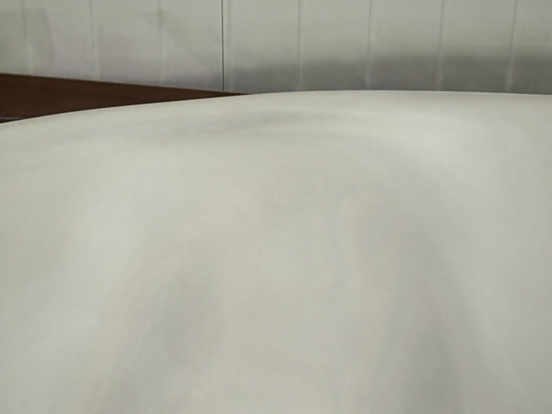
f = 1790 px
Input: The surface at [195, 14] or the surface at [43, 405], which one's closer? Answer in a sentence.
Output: Out of the surface at [43, 405] and the surface at [195, 14], closest to the camera is the surface at [43, 405].
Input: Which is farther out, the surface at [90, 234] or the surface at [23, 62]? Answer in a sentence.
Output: Of the surface at [90, 234] and the surface at [23, 62], the more distant from the viewpoint is the surface at [23, 62].
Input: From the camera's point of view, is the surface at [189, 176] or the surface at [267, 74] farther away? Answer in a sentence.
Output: Seen from the camera, of the surface at [267, 74] and the surface at [189, 176] the further one is the surface at [267, 74].
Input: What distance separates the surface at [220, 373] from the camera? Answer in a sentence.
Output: The camera sees the surface at [220, 373] at a depth of 95.8 centimeters.
